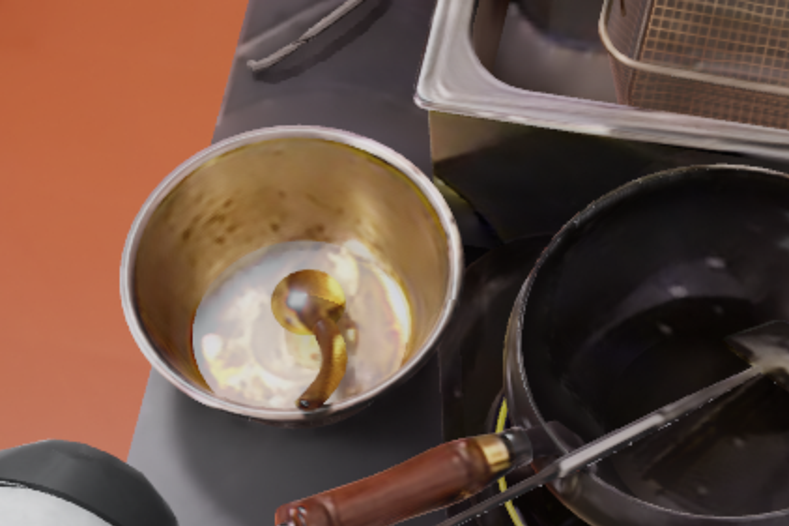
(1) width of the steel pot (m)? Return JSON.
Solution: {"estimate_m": 0.21}
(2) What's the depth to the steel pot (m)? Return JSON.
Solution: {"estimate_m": 2.49}
